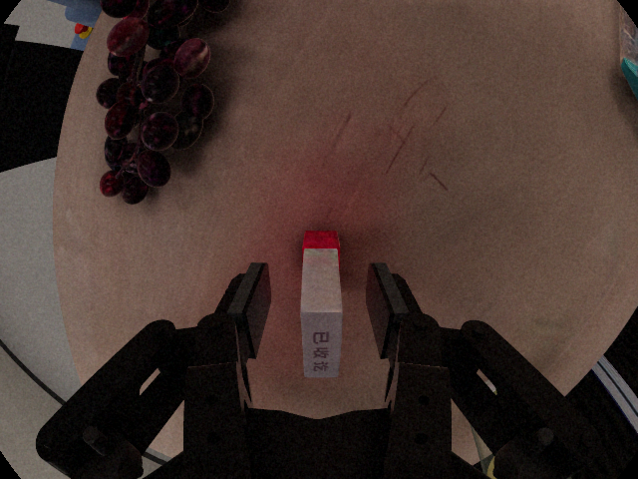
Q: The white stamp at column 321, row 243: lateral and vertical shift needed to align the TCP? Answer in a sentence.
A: Getting the TCP in line with the white stamp at column 321, row 243 takes 0.1 cm to the right and 1.3 cm up.
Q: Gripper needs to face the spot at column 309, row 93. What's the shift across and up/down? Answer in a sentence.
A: Aligning the claw with the spot at column 309, row 93 in the tool frame takes 0.4 cm to the left and 8.3 cm up.
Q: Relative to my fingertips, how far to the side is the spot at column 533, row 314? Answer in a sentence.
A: For the fingers to line up with the spot at column 533, row 314, the hand should shift 18.3 cm to the right.
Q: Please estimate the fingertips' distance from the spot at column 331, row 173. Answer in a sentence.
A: The separation between the fingertips and the spot at column 331, row 173 measures 5.6 cm.
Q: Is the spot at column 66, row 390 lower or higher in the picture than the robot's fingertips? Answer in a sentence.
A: In the picture, the spot at column 66, row 390 appears lower than the robot's fingertips.
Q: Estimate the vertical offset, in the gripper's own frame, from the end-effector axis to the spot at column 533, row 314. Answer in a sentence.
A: In end-effector coordinates, the vertical delta from the gripper's pointing axis to the spot at column 533, row 314 is 6.1 cm down.
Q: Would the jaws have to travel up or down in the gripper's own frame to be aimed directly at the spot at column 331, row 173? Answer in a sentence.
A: In the gripper's frame, the vertical direction toward the spot at column 331, row 173 is up.
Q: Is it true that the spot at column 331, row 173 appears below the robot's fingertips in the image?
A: No.
